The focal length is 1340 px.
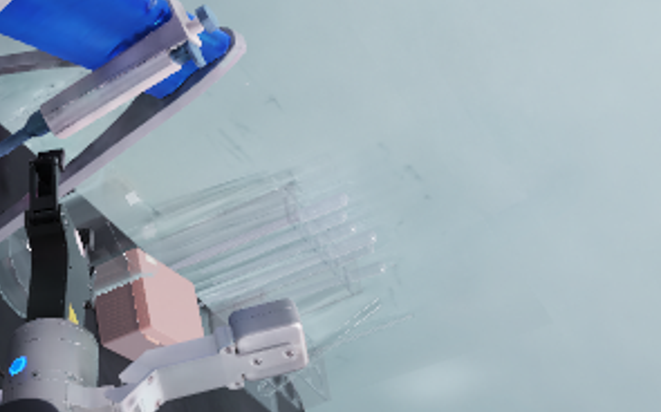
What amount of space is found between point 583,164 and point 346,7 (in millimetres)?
360

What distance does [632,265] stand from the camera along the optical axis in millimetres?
1562

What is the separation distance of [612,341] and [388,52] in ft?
2.127

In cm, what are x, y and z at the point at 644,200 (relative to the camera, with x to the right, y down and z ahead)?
(33.2, -0.6, 145.9)

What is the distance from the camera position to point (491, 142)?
4.396ft

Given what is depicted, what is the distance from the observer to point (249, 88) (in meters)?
1.223

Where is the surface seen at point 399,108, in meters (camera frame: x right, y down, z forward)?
(0.065, -0.092, 1.277)

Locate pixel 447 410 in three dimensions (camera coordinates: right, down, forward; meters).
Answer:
(0.154, 0.272, 1.793)

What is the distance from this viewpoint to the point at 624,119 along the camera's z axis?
52.84 inches

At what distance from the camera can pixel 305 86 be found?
1.232 m

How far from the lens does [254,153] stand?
129.9cm

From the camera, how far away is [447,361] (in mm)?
1685

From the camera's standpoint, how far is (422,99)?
1.272 meters

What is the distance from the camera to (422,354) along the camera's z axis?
1.662m

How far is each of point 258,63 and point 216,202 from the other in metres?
0.205
